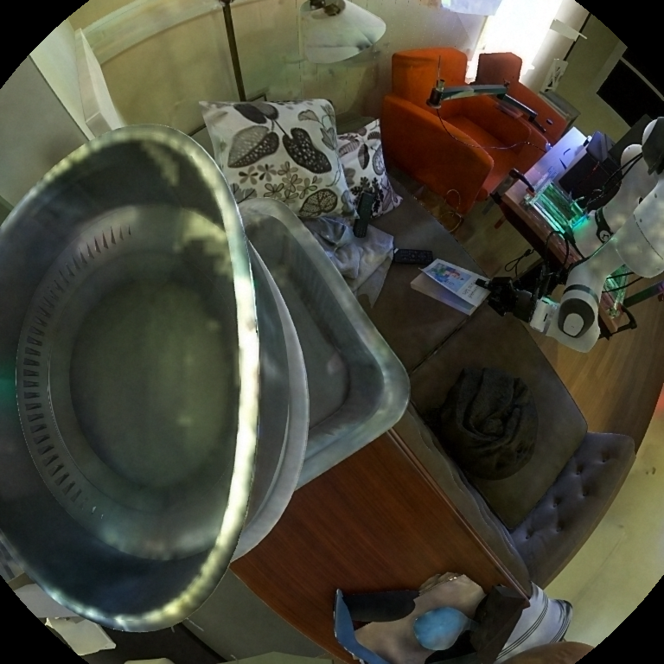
Do you think the metal bowl at 125,530 or the black box at 499,605 is closer to the camera? Comparing the metal bowl at 125,530 and the black box at 499,605, the smaller distance from the camera belongs to the metal bowl.
Of the surface at 353,407 and the dark grey blanket at 474,430, which sits deeper in the scene? Of the surface at 353,407 and the dark grey blanket at 474,430, the one sitting further away is the dark grey blanket at 474,430.
The blue curved utensil at 341,622 and the black remote at 415,256: which of them is farther from the lens? Between the blue curved utensil at 341,622 and the black remote at 415,256, the greater distance from the camera belongs to the black remote.
Taking the surface at 159,181 as the closer one, how much farther is the surface at 152,242? In meters, please. The depth gap between the surface at 159,181 and the farther surface at 152,242 is 0.040 m.
Tell me which of the surface at 67,260 and the surface at 312,616 sits nearer to the lens. Out of the surface at 67,260 and the surface at 312,616, closest to the camera is the surface at 67,260.
I want to know how far the surface at 31,218 is from the camera. In meters, please. The surface at 31,218 appears at a camera distance of 0.102 m.
How far back from the lens is the surface at 144,356? In meters, please. The estimated depth of the surface at 144,356 from the camera is 0.161 m.
